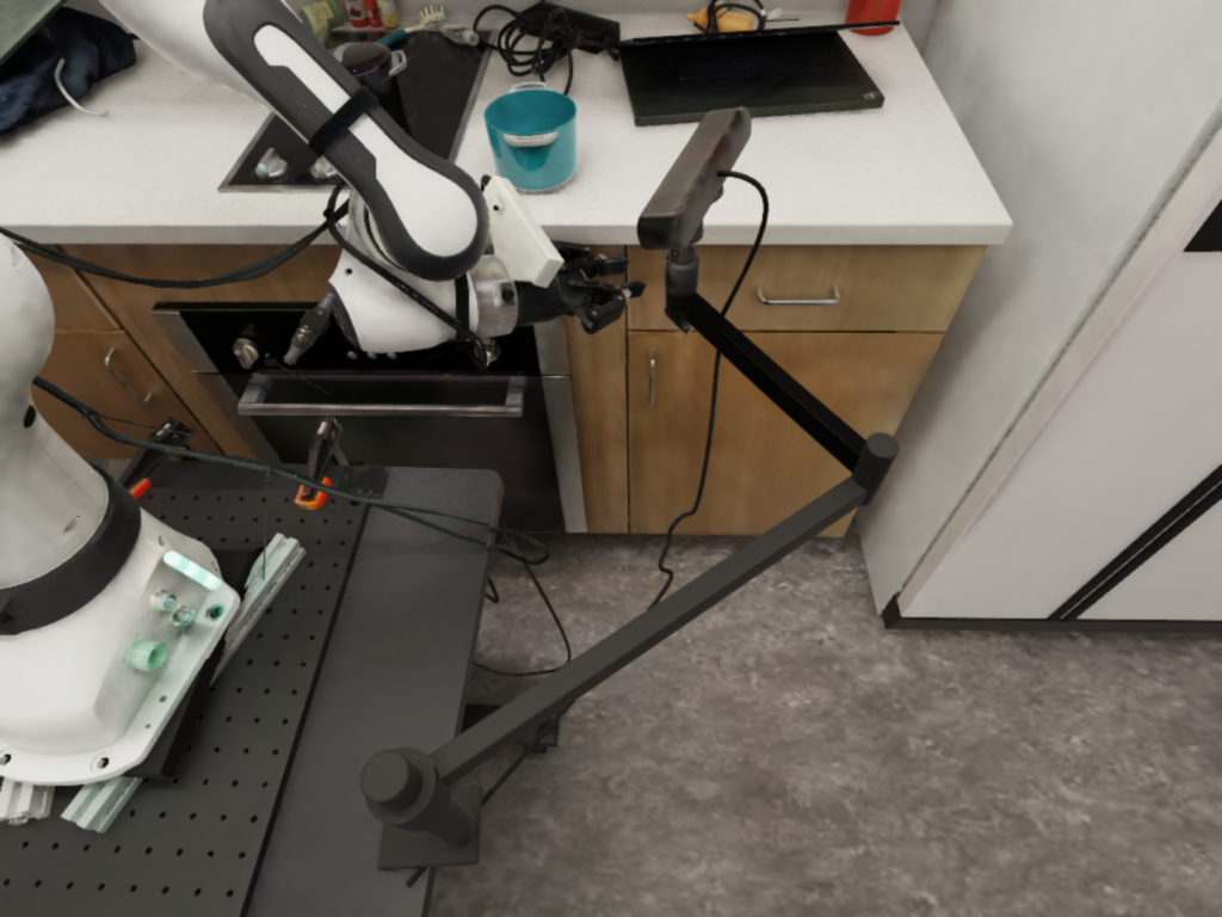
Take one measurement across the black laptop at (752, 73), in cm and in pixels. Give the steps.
True size ≈ 35.9 cm
Edges: (624, 83), (862, 66)
Apparent size = √((862 − 624)² + (83 − 66)²) = 239 px
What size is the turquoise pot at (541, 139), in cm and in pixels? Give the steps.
True size ≈ 10.9 cm
Edges: (488, 138), (577, 134)
Apparent size = √((577 − 488)² + (138 − 134)²) = 89 px
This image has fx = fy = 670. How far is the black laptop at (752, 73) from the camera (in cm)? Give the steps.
Distance = focal length × true size / apparent size = 670 × 35.9 / 239 = 100.6 cm
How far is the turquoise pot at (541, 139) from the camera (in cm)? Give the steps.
Distance = focal length × true size / apparent size = 670 × 10.9 / 89 = 82.1 cm
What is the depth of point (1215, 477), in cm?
90.5
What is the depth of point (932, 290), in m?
0.897
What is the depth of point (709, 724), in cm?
130.5
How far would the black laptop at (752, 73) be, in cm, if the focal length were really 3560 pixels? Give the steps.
Distance = focal length × true size / apparent size = 3560 × 35.9 / 239 = 534.7 cm
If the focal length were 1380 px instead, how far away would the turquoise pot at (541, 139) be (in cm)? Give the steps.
Distance = focal length × true size / apparent size = 1380 × 10.9 / 89 = 169.0 cm
